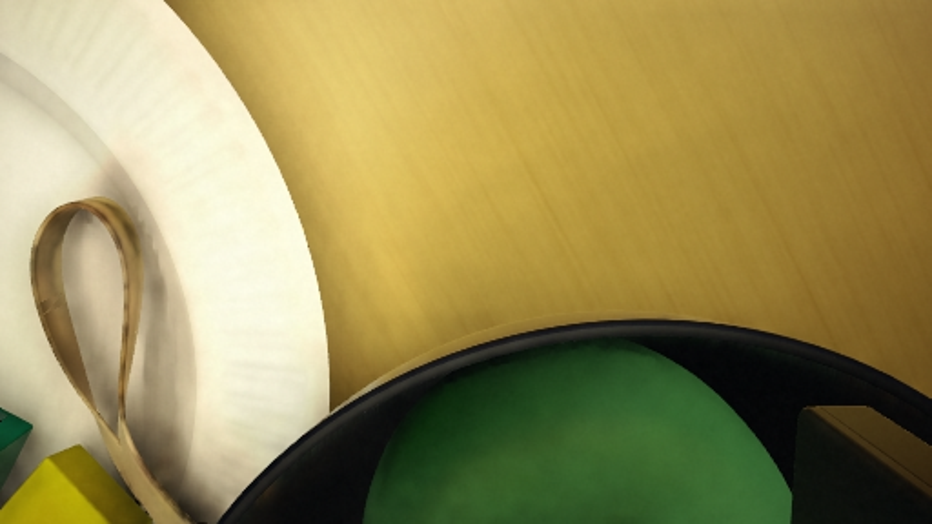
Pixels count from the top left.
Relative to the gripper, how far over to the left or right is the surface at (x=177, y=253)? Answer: Left: 2 inches
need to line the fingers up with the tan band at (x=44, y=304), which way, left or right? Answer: Left
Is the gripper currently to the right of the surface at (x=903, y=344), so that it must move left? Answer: No
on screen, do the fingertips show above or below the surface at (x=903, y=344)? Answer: Below
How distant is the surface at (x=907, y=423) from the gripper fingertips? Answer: Around 4 inches
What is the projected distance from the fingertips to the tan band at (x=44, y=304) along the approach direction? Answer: Around 3 inches
